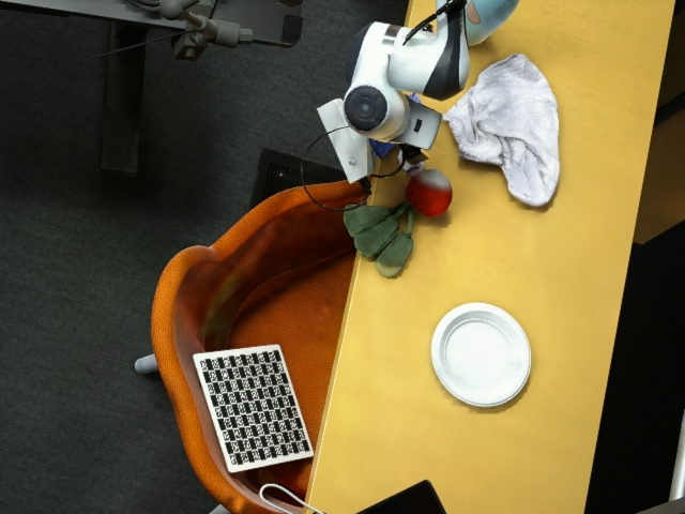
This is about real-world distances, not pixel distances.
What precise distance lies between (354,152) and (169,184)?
89.5cm

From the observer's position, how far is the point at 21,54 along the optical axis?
5.200 meters

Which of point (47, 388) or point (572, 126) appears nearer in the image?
point (572, 126)

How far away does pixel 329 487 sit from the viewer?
4.400 metres

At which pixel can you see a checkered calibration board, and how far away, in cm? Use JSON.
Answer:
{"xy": [247, 382], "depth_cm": 459.9}

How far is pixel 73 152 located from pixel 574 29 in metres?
1.030

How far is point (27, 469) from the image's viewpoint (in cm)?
502.4

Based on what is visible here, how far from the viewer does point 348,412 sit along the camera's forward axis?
443.8 cm

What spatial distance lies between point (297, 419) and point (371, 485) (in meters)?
0.324

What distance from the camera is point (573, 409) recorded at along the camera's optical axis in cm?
455.6

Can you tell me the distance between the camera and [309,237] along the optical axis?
4.764 m

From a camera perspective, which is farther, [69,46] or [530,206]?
[69,46]

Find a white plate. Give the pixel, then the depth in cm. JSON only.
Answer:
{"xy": [474, 363], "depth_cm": 452.0}

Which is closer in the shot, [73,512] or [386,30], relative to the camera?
[386,30]

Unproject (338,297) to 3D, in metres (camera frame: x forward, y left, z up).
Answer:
(4.797, 0.006, -0.069)

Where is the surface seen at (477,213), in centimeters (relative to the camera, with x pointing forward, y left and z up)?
(458.5, -22.4, 7.2)

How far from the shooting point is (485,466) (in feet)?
14.723

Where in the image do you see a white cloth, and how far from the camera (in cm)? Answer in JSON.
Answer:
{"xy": [499, 111], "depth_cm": 461.7}

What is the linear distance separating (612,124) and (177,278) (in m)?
0.840

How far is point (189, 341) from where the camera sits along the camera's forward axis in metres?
4.527
